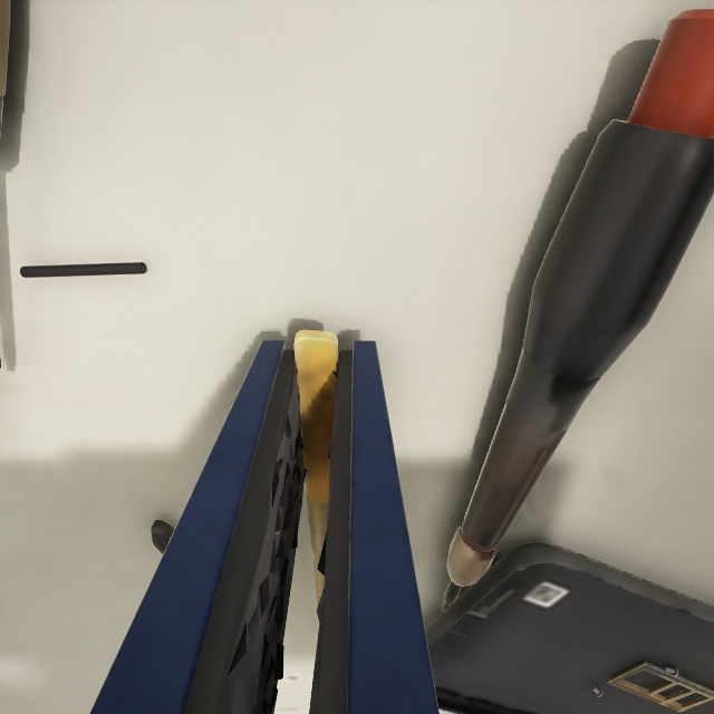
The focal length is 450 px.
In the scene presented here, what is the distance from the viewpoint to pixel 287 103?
0.066m

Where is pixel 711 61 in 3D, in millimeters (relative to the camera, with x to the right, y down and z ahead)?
(40, -33, 51)

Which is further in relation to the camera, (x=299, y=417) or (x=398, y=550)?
(x=299, y=417)

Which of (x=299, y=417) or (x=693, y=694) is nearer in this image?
(x=299, y=417)

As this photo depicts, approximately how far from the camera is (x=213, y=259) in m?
0.078

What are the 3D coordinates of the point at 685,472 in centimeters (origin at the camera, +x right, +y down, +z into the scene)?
(7.5, 2.6, 10.4)

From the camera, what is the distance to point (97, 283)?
80mm

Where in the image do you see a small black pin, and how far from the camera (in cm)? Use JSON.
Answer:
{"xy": [41, 272], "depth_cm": 7.7}

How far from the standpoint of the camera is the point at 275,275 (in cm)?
7.9

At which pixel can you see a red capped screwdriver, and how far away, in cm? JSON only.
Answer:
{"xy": [625, 219], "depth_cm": 5.9}

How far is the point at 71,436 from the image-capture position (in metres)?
0.098

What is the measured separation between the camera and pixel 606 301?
0.210 feet

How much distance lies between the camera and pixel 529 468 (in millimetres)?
86

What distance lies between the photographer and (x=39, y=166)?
0.231ft

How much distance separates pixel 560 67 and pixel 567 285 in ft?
0.100

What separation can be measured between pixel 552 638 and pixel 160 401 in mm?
132
